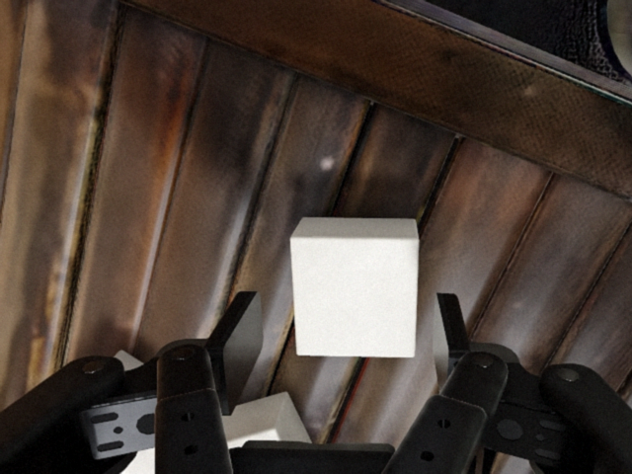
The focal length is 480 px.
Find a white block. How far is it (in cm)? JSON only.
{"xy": [364, 304], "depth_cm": 18.0}
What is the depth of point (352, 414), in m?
0.229
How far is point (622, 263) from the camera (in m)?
0.201
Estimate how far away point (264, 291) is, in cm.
20.8
